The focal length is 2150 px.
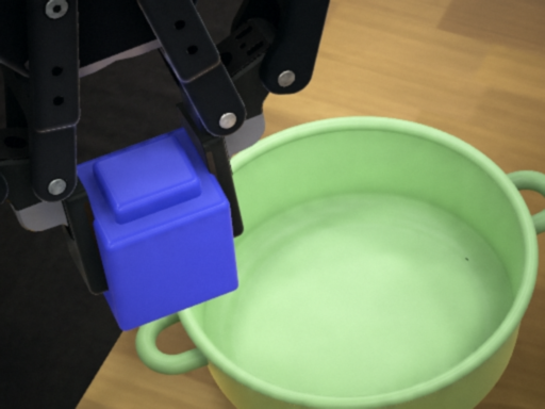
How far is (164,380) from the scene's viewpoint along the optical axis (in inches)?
38.30

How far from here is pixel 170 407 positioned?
3.160ft

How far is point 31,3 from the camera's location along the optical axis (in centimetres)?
52.5

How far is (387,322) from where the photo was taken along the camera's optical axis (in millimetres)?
947

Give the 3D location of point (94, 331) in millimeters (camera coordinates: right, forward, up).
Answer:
(-158, 1906, -113)

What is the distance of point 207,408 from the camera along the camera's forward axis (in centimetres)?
96.1

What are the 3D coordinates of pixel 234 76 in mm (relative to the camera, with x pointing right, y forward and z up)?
(-10, 573, 34)

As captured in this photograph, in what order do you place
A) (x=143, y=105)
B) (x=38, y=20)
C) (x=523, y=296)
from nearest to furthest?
(x=38, y=20) < (x=523, y=296) < (x=143, y=105)

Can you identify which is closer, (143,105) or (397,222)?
(397,222)

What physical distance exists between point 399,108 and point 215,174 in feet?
1.602

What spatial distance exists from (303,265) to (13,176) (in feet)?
1.377

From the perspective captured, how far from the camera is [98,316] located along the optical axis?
6.286 ft

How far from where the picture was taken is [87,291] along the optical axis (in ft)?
6.351

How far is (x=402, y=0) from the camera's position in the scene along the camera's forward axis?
111.3 cm

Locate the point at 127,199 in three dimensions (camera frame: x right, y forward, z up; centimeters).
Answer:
(-3.9, 57.2, 0.1)

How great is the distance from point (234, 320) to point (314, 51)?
15.66 inches

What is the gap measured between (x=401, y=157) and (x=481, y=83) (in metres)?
0.121

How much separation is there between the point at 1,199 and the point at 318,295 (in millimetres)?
415

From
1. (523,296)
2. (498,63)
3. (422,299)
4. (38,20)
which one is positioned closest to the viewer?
(38,20)

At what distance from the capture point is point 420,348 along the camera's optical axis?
936 mm

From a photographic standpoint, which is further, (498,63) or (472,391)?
(498,63)

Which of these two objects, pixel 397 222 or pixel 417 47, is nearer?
pixel 397 222

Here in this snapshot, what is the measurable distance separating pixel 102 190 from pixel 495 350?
0.332 metres
